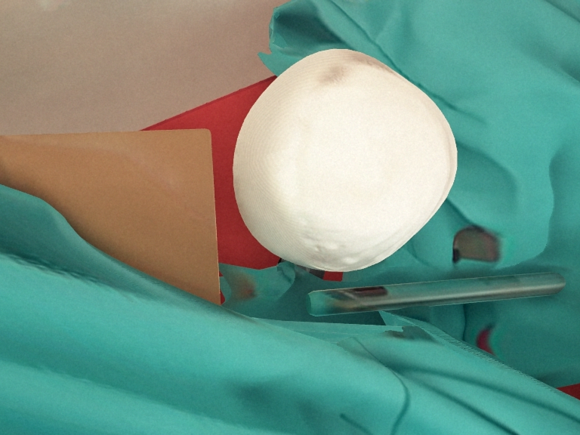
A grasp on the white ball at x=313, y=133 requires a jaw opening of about 7 cm.
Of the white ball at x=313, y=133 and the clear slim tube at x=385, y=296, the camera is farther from the clear slim tube.
